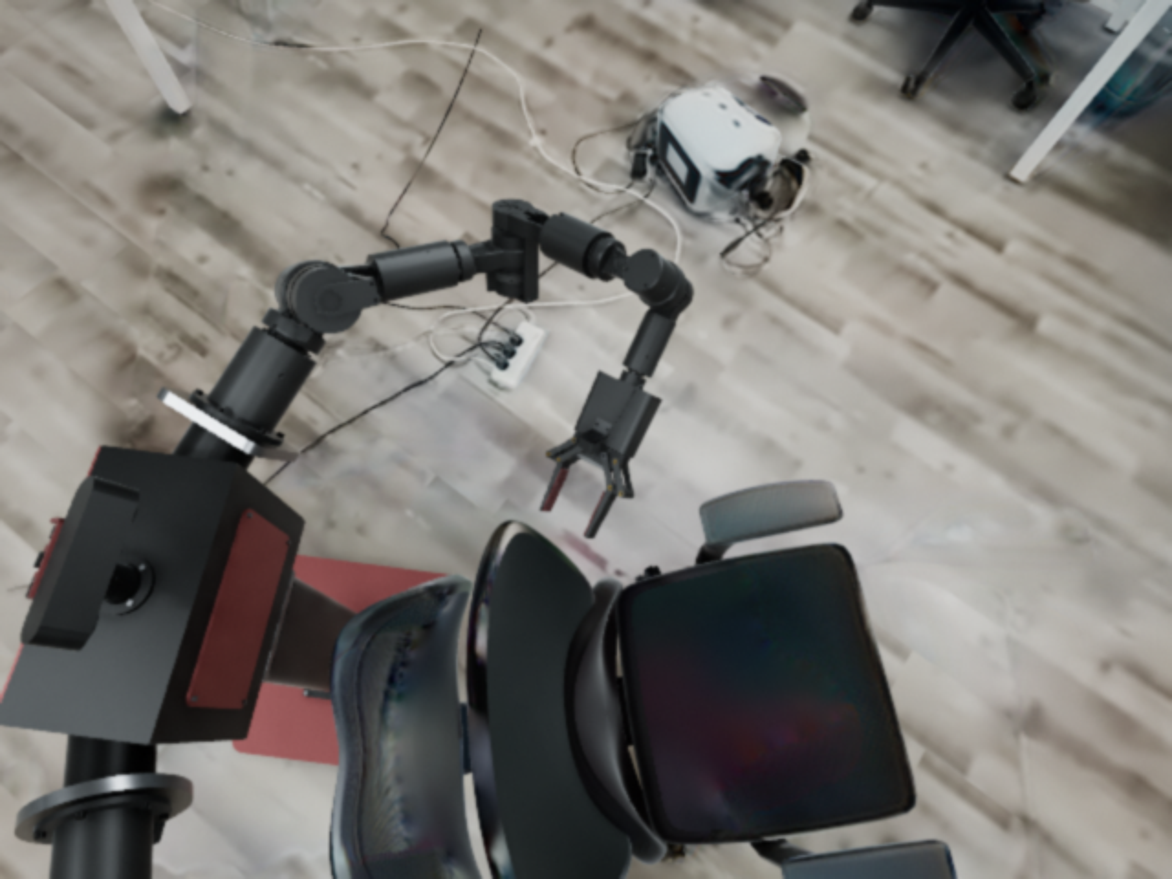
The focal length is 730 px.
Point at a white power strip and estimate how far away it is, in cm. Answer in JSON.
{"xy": [504, 368], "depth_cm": 206.9}
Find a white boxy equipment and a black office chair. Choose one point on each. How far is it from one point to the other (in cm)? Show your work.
White boxy equipment: pixel (693, 129), depth ≈ 221.4 cm
Black office chair: pixel (773, 683), depth ≈ 137.7 cm
Offset in the image plane ≈ 140.1 cm
Depth offset = 221.4 - 137.7 = 83.7 cm
Distance = √(offset in the image plane² + depth offset²) = √(140.1² + 83.7²) = 163.2 cm
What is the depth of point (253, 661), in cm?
98.4
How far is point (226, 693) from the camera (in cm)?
91.3
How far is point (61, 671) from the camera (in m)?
0.780
